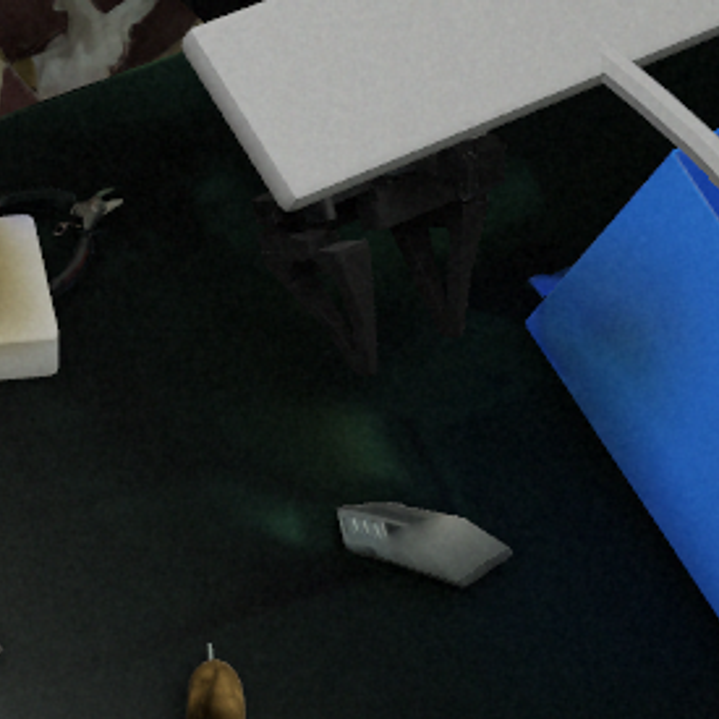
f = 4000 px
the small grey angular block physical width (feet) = 0.1
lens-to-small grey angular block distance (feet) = 7.1
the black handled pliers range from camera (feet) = 7.1
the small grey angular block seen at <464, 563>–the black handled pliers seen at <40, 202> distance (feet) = 1.0
